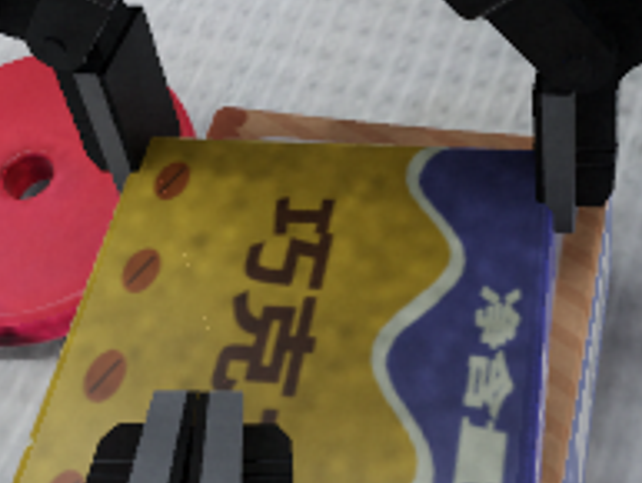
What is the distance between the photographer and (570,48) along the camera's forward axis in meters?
0.19

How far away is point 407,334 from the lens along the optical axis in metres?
0.21

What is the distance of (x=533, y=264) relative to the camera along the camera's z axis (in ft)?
0.70

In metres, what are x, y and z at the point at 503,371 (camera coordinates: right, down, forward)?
(0.031, 0.022, 0.205)

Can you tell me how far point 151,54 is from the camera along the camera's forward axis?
0.798 ft

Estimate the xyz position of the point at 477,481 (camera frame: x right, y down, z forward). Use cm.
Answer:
(2.5, 3.8, 19.5)

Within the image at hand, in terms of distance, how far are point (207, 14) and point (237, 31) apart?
0.01 metres

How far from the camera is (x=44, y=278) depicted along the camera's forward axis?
0.30 m

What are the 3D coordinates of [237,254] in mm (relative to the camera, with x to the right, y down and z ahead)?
(-16, 2, 227)

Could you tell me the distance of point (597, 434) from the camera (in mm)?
270

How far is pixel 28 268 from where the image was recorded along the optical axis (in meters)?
0.31

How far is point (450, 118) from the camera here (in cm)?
32.5

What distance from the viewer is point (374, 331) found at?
213 mm
